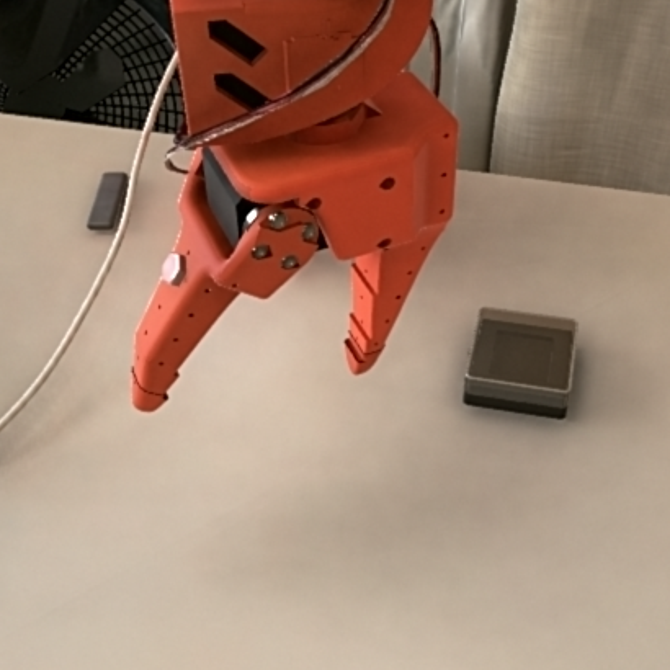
| the small black case at pixel <507, 371> depth (from camera) | 42.9 cm |
| the surface at <350, 422> → the small black case at pixel <507, 371> length | 6.6 cm |
| the surface at <584, 156> camera range | 114.6 cm |
| farther object (the surface at <486, 249> | the surface at <267, 30>) | The surface at <486, 249> |
